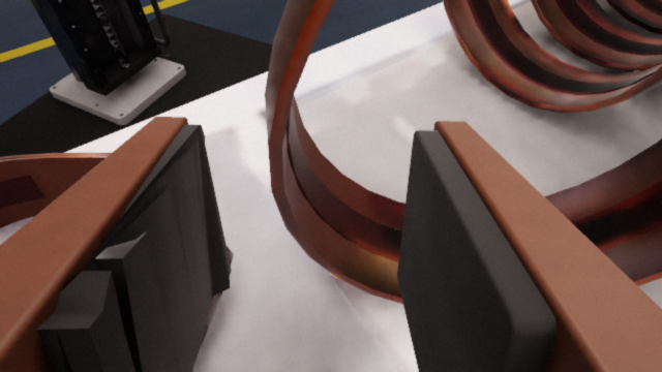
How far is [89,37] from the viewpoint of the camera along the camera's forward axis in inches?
29.23

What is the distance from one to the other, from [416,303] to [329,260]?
0.079 metres

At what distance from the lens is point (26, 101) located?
1.448 m

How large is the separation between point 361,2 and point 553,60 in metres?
1.640

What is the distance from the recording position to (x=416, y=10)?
1697 millimetres

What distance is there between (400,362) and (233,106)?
0.158 metres

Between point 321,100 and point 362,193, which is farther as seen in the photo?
point 321,100

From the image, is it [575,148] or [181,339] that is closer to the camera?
[181,339]

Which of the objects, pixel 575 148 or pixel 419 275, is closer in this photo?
pixel 419 275

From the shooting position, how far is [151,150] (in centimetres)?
5.0

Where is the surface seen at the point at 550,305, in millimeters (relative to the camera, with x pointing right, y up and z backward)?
(15, -8, -30)

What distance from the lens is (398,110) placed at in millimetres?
236

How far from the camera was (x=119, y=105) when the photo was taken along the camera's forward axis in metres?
0.789

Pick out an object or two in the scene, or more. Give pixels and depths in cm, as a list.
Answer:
- headband (353, 236): 15.2 cm

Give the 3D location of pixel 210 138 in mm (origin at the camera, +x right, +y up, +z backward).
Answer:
(-61, 24, -228)

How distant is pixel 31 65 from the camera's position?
1.579 meters

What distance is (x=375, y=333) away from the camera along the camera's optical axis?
161mm

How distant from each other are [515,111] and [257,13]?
1.673m
